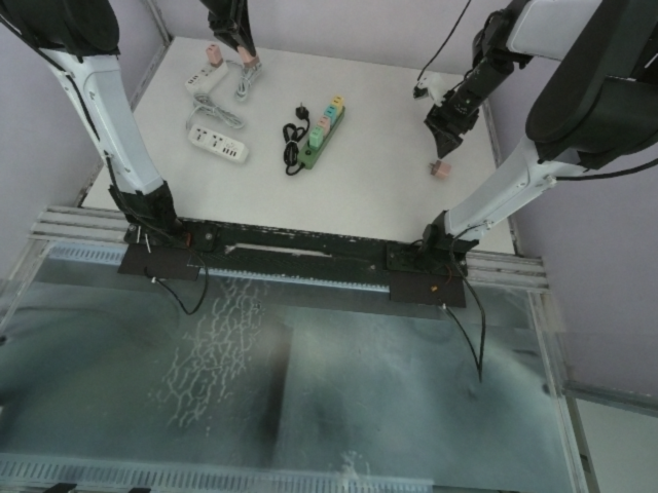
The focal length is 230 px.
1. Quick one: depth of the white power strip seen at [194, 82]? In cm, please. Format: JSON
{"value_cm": 70}
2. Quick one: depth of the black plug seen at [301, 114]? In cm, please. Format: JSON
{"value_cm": 70}
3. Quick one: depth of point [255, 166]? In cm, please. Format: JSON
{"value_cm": 65}
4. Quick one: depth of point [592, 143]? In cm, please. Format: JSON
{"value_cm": 23}
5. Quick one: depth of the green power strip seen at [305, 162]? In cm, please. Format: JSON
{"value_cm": 63}
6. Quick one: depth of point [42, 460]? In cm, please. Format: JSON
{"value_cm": 40}
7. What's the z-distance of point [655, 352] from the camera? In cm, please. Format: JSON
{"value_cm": 39}
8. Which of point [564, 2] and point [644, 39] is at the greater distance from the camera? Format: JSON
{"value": "point [564, 2]"}
